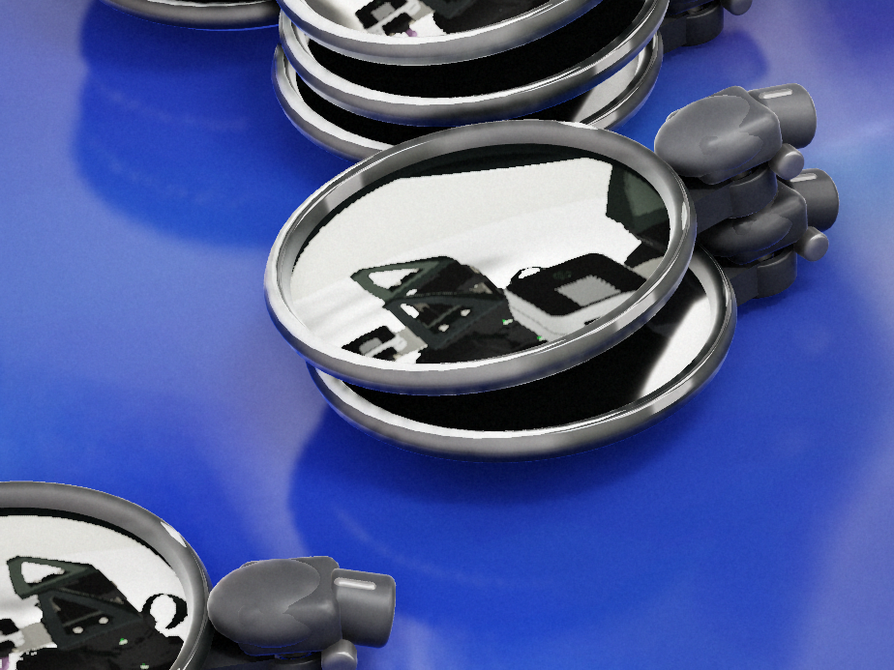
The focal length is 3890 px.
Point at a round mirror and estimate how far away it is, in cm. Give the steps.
Pixel: (475, 303)
Edge pixels: (265, 300), (772, 199)
Size in the image = √((772 − 265)² + (300 − 199)²) = 517 px
Physical size ≈ 9.8 cm
Distance = focal length × physical size / size in the image = 3890 × 9.8 / 517 = 73.7 cm
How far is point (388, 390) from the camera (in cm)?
69.1
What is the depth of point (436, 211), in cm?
72.8
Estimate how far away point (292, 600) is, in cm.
65.2
